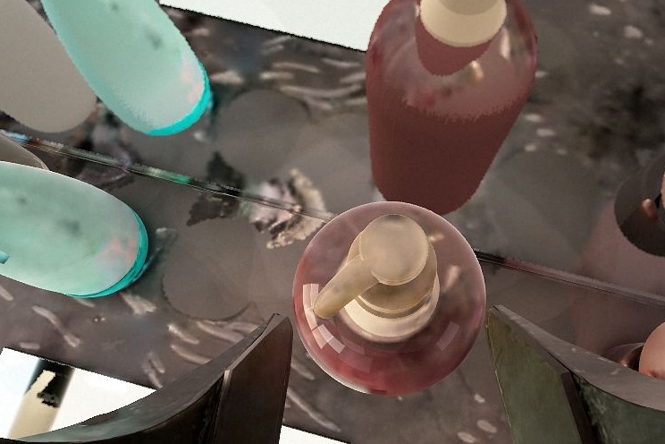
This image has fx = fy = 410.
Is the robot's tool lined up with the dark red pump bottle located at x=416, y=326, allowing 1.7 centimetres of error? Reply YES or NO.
NO

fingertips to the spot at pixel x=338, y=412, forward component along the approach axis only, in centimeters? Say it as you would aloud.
four centimetres

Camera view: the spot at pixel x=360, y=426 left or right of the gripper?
left

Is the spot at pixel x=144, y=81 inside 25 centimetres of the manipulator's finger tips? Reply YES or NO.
YES

